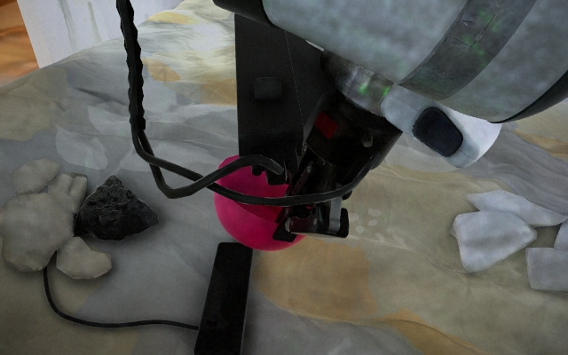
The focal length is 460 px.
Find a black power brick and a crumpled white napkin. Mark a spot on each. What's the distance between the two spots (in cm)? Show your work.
Black power brick: at (228, 266), depth ≈ 53.3 cm
Crumpled white napkin: at (482, 250), depth ≈ 55.6 cm
Gap across the image ≈ 30.7 cm
Depth gap = 55.6 − 53.3 = 2.3 cm
Total distance = √(gap across the image² + depth gap²) = √(30.7² + 2.3²) = 30.8 cm
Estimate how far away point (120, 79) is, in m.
0.939
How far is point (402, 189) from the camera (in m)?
0.642
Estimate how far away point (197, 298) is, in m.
0.512
